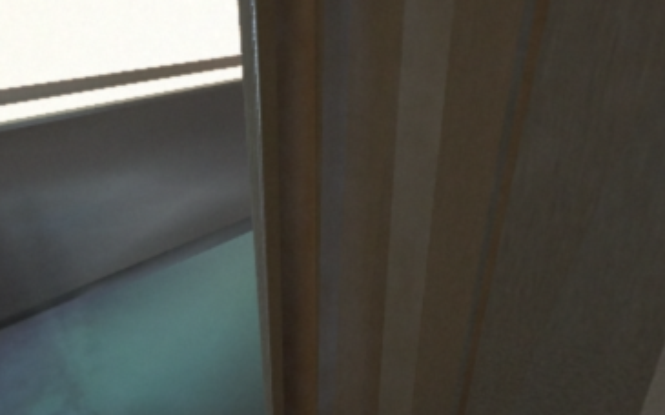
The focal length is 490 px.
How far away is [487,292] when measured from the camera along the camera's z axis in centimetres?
19.2

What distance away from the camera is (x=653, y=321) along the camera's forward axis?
178 millimetres

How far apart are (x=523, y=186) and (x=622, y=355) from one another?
0.243 feet

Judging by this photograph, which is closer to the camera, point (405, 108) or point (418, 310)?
point (405, 108)

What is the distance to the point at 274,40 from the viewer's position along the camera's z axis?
84 millimetres

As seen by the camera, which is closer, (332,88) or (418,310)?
(332,88)

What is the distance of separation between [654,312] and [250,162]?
153mm

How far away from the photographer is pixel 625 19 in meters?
0.15

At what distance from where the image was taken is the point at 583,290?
182 millimetres

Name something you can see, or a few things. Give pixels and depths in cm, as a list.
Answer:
- curtain [294,108]: 9.1 cm

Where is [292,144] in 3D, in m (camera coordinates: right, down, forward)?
(-0.008, -0.012, 0.094)

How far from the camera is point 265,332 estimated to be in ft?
0.73

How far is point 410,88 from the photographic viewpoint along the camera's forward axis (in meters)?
0.13

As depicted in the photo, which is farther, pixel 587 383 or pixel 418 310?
pixel 587 383

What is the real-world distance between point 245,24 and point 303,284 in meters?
0.10

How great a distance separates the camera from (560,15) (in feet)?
0.49

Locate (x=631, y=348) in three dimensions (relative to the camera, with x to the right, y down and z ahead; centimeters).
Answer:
(10.6, 5.0, 18.4)
